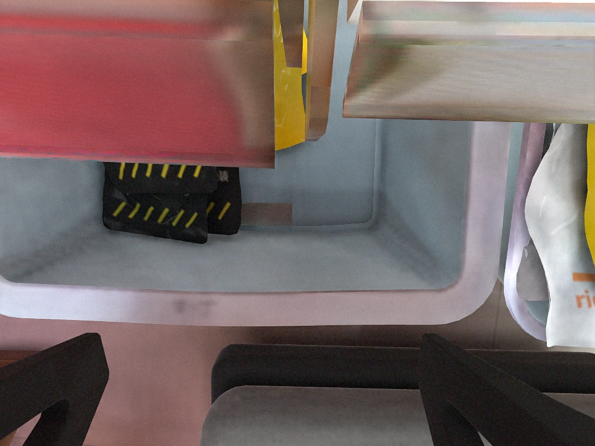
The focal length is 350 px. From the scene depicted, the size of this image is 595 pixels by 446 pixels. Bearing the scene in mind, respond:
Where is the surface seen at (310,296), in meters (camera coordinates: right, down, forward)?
(0.007, 0.037, 0.176)

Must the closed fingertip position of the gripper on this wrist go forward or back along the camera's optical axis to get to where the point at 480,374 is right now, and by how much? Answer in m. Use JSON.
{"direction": "back", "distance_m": 0.027}

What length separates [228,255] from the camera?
0.753 ft

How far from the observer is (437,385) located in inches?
2.95

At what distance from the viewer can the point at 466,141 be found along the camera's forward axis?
0.17 meters

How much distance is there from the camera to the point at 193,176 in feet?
0.73

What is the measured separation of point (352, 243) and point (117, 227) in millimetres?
174

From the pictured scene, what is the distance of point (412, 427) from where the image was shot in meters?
0.32

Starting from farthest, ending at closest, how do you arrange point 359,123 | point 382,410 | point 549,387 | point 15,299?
point 549,387 → point 382,410 → point 359,123 → point 15,299

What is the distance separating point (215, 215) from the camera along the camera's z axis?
0.26 metres

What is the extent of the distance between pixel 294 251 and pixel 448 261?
10.0 cm

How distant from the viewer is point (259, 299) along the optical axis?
17.6 centimetres

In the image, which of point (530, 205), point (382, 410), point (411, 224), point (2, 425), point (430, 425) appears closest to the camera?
point (2, 425)

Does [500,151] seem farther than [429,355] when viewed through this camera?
Yes

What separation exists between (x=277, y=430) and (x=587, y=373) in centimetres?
35.6

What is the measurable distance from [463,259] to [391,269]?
0.147 ft

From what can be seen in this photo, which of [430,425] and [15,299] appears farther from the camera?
[15,299]

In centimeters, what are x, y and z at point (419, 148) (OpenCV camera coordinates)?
(7.5, -4.5, 21.2)

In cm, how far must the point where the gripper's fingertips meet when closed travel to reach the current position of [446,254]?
13.3

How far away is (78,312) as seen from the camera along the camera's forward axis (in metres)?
0.18

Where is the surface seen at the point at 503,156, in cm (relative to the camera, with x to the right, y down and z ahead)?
(9.7, -3.1, 16.3)

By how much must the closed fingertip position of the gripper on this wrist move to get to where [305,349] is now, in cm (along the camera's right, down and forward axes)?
(1.9, 12.1, 33.4)

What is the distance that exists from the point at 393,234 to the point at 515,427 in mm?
204

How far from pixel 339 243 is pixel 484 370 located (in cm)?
19.6

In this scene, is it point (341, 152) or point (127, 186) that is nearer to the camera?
point (127, 186)

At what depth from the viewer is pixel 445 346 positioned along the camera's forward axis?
74mm

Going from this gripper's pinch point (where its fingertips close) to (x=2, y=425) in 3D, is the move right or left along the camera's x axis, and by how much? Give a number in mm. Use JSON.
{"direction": "left", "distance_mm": 40}
